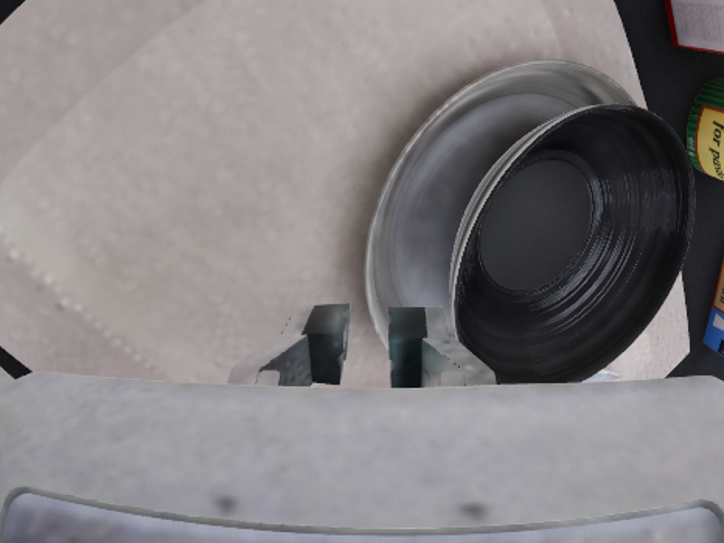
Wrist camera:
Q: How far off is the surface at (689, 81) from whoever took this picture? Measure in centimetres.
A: The estimated depth of the surface at (689, 81) from the camera is 23.7 centimetres.
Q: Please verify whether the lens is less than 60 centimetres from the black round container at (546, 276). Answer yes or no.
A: Yes.
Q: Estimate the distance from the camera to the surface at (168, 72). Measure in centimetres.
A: Along the camera's viewing axis, the surface at (168, 72) is 15.7 centimetres out.
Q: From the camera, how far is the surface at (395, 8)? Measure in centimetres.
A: The surface at (395, 8) appears at a camera distance of 17.2 centimetres.
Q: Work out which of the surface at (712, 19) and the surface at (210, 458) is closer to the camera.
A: Between the surface at (712, 19) and the surface at (210, 458), the one that comes first in depth is the surface at (210, 458).
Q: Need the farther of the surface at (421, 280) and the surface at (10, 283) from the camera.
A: Checking the surface at (421, 280) against the surface at (10, 283), the farther from the camera turns out to be the surface at (421, 280).
